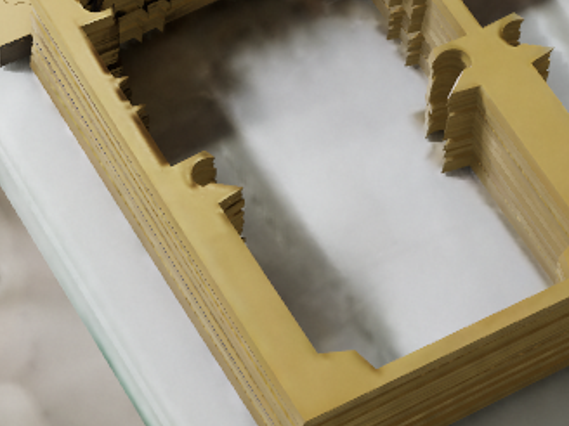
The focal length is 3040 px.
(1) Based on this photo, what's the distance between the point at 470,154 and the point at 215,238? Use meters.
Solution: 0.24 m
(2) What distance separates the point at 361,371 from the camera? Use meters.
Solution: 1.96 m
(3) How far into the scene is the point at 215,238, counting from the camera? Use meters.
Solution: 2.02 m
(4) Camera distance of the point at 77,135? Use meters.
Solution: 2.17 m
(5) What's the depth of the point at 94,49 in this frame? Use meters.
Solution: 2.10 m
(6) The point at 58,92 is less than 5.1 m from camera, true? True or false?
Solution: true
